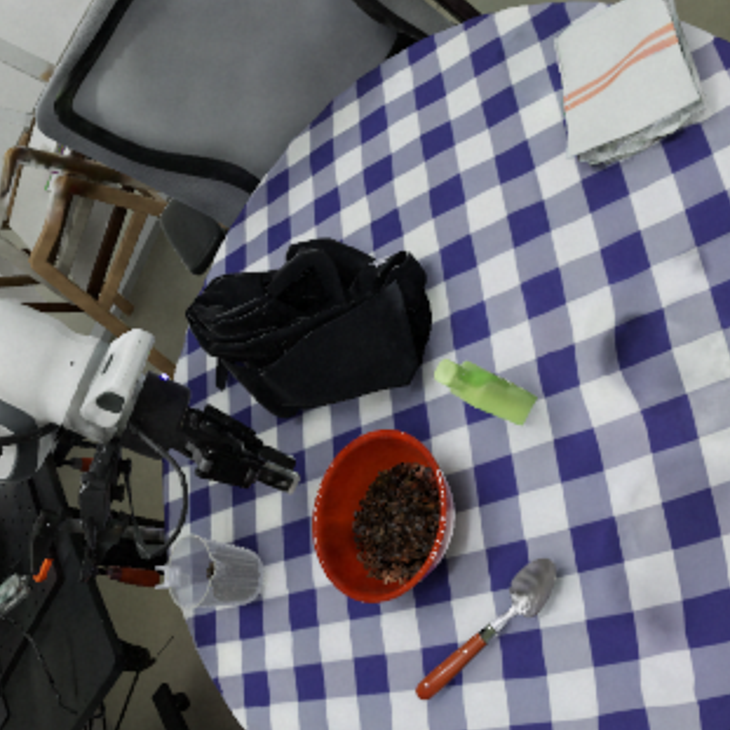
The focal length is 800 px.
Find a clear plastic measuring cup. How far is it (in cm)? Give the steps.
Position in the image: (245, 578)
Edges: (164, 572), (262, 572)
Span in the image = 262 − 164 = 98 px
Physical span ≈ 11.4 cm
Distance = focal length × physical span / span in the image = 800 × 11.4 / 98 = 93.1 cm
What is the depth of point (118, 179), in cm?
199.1
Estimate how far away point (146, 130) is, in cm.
97.2
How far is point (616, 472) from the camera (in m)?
0.66
